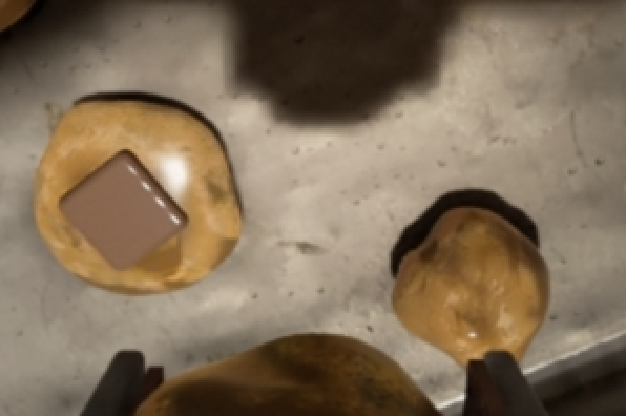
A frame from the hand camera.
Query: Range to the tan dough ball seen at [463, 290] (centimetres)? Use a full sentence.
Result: The depth of the tan dough ball seen at [463, 290] is 18.5 cm.
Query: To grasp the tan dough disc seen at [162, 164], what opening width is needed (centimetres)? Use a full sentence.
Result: The physical width of the tan dough disc seen at [162, 164] comes out to 5.8 cm.
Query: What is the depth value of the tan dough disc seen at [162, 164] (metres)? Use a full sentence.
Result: The distance between the lens and the tan dough disc seen at [162, 164] is 0.196 m.
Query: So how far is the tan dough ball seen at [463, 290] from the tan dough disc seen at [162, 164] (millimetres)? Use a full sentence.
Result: Taking depth into account, the tan dough ball seen at [463, 290] and the tan dough disc seen at [162, 164] are 89 mm apart.
